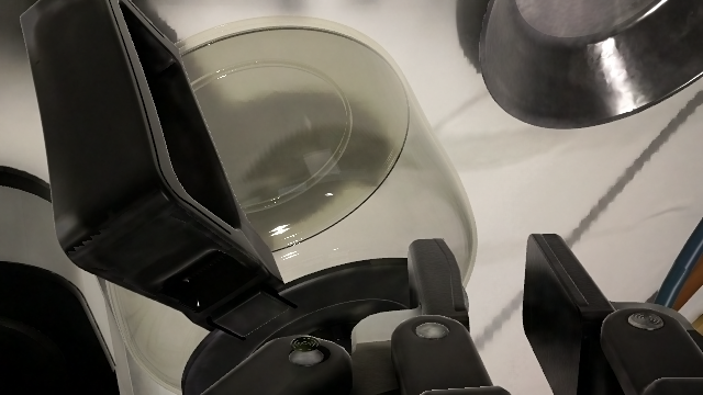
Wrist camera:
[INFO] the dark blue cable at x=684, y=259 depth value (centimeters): 37.6
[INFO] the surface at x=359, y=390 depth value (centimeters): 11.9
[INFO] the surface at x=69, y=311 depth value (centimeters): 29.0
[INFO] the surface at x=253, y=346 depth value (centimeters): 24.4
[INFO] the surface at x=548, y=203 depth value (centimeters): 43.4
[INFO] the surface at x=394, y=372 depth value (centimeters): 12.1
